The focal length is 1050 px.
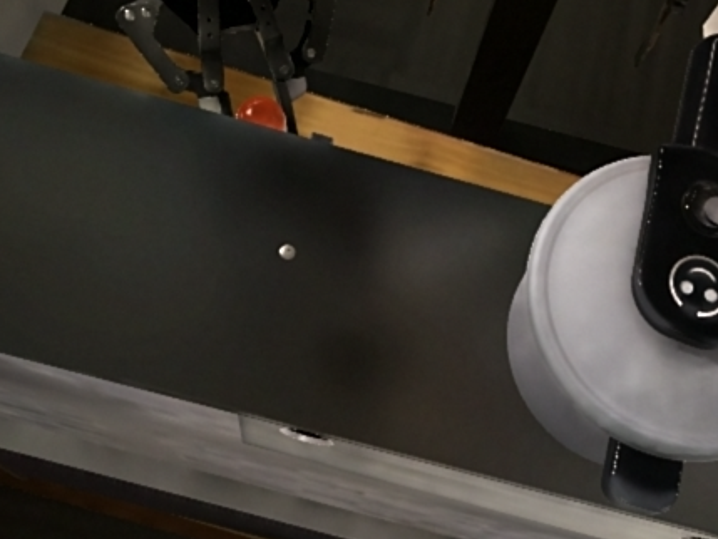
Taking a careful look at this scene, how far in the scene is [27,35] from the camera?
5.898ft

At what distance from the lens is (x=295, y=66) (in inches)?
25.29

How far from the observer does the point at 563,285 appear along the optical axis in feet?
1.39

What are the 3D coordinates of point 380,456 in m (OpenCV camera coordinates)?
(0.013, 0.099, 0.567)

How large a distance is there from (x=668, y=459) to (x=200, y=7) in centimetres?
37.4

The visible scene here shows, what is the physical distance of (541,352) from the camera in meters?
0.42

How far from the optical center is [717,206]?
0.42 m

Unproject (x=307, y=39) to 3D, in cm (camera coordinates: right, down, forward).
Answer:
(-3.1, -14.1, 63.6)

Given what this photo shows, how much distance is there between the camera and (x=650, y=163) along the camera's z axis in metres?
0.45

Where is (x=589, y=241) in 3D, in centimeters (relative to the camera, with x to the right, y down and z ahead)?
(9.6, -1.1, 42.7)

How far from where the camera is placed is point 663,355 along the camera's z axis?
410 millimetres

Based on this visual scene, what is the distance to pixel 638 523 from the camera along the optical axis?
1.837 feet

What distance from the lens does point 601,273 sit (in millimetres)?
421

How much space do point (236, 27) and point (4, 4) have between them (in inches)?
46.53
